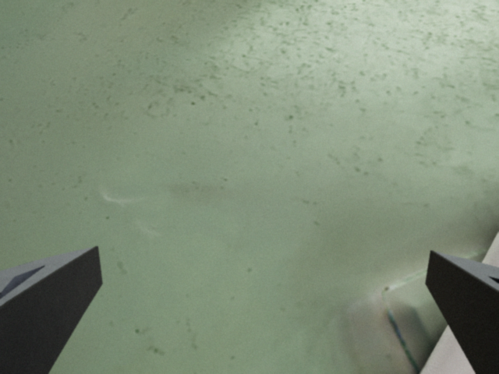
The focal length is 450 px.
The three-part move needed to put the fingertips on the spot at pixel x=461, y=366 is four inches right, four inches down and three inches forward.
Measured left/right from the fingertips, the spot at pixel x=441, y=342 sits four inches right.
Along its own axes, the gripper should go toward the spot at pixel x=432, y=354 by four inches right and five inches down.
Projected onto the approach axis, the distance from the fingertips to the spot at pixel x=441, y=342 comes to four inches.
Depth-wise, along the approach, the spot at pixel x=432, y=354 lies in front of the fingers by four inches.
